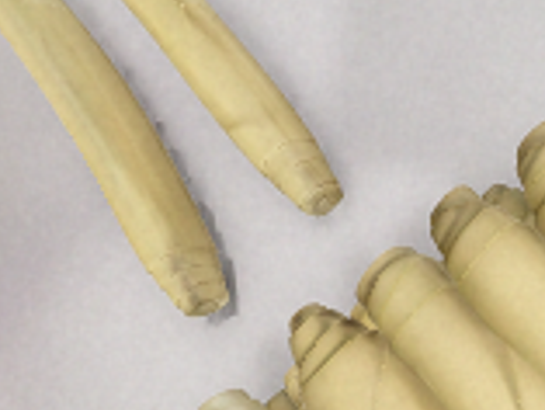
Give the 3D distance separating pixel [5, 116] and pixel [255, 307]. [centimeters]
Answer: Straight line: 20.0 cm.
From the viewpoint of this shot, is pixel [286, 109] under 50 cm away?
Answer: yes
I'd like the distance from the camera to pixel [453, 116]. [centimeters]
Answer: Pixel [453, 116] sits about 22.5 cm away.
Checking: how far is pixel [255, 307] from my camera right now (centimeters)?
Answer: About 26.8 cm from the camera.
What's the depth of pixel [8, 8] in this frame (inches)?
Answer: About 14.0 in.
